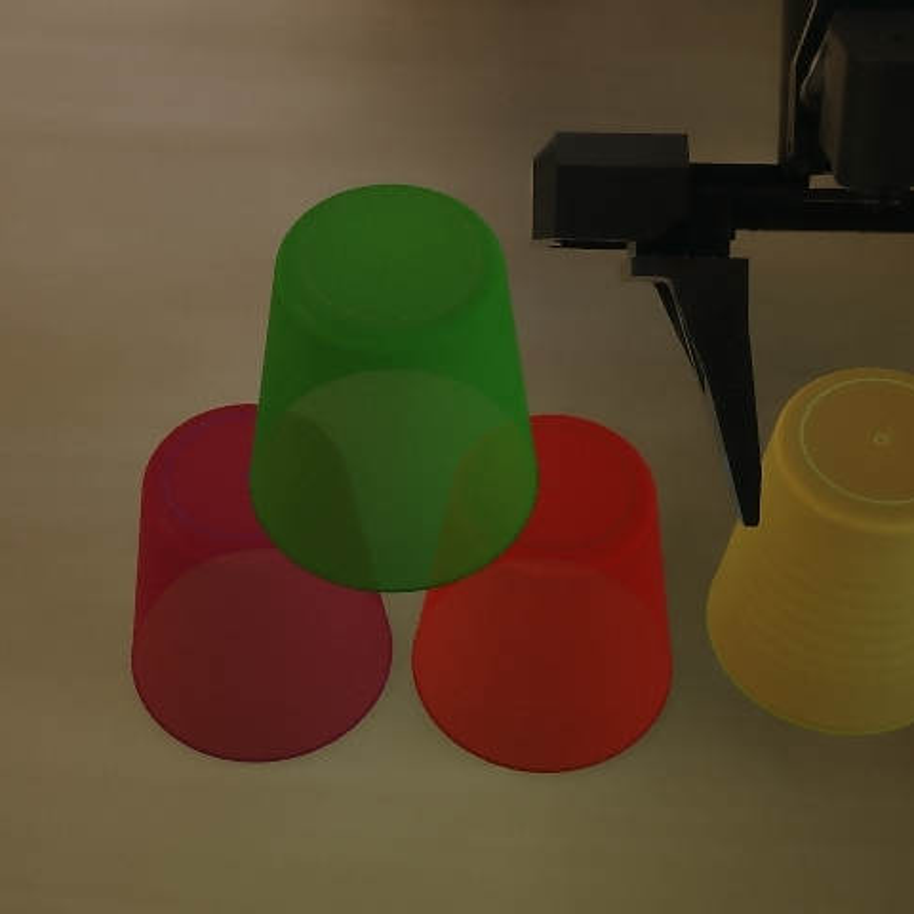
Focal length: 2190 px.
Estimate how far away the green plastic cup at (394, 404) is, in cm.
54.9
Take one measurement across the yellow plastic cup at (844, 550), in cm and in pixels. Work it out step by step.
Real size ≈ 10.3 cm
Edge pixels: (832, 732), (857, 367)
Apparent size = √((857 - 832)² + (732 - 367)²) = 366 px
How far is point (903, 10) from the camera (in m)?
0.540
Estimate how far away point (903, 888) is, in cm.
59.9
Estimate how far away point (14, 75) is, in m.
0.799
